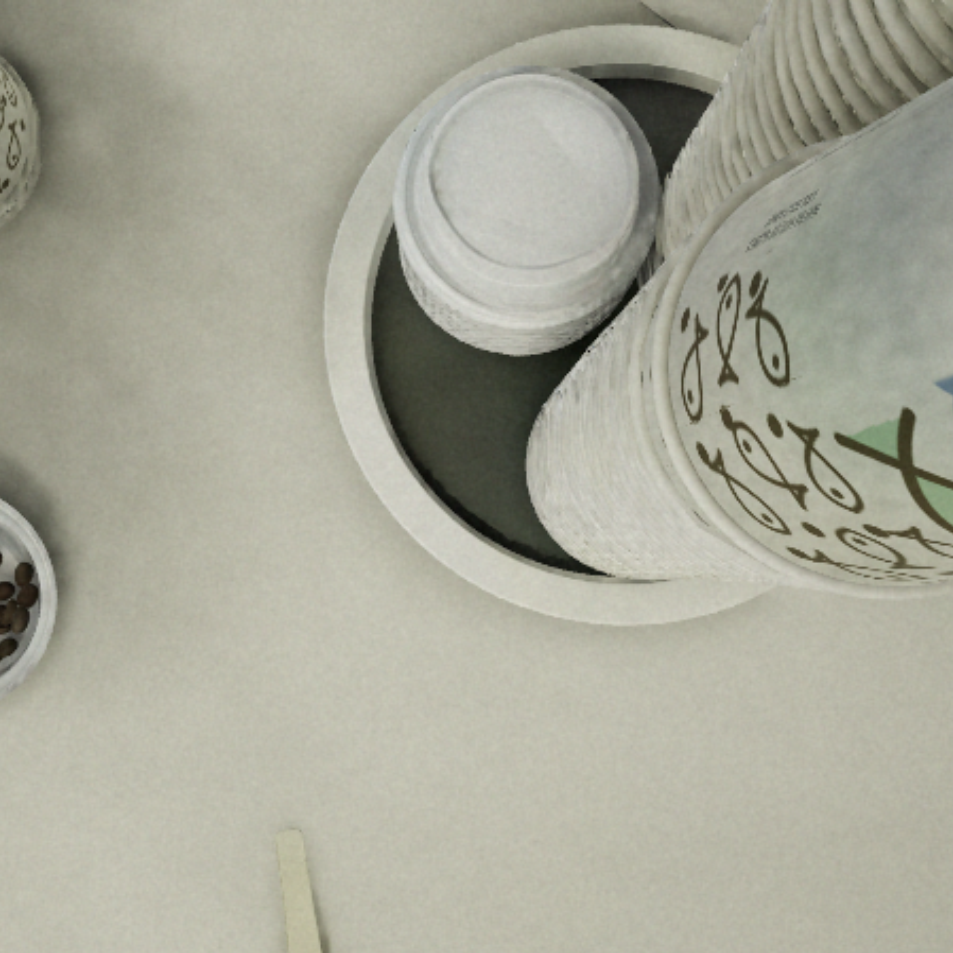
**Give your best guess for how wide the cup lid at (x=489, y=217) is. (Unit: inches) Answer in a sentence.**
The cup lid at (x=489, y=217) is approximately 3.6 in in width.

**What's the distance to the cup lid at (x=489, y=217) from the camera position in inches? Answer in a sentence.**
In this image, the depth of the cup lid at (x=489, y=217) is roughly 17.1 in.

